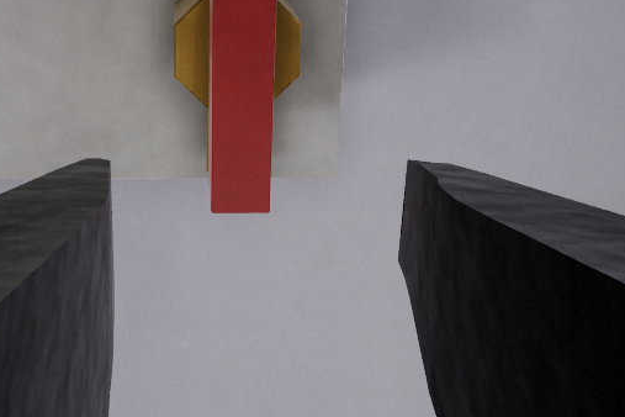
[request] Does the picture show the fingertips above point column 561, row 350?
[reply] Yes.
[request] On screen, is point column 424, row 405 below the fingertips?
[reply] Yes.
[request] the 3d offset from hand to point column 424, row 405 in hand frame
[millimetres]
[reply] I can touch point column 424, row 405 with my fingertips by moving 52 mm to the right, 101 mm down and 117 mm forward.
